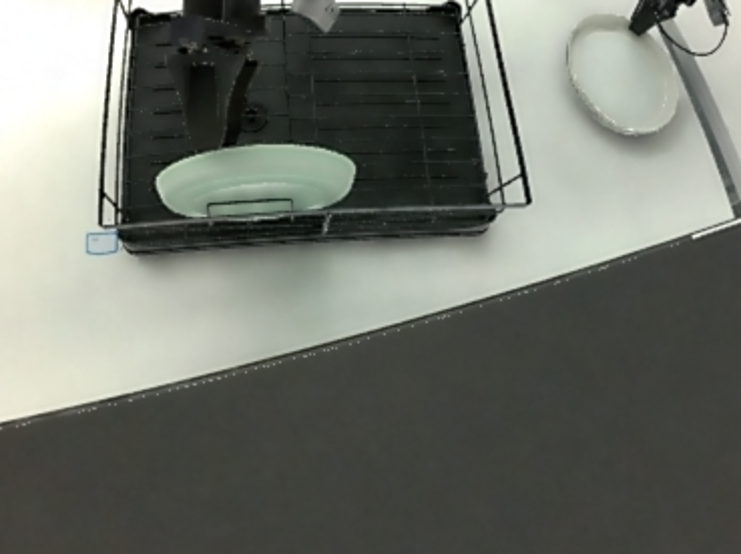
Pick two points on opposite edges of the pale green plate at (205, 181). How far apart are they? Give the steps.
True span ~ 17.3 cm
Edge pixels: (156, 185), (355, 173)
Apparent span = sqrt((355 - 156)**2 + (185 - 173)**2) = 199 px
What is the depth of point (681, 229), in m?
0.674
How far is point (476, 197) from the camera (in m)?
0.629
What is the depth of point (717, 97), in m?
0.725
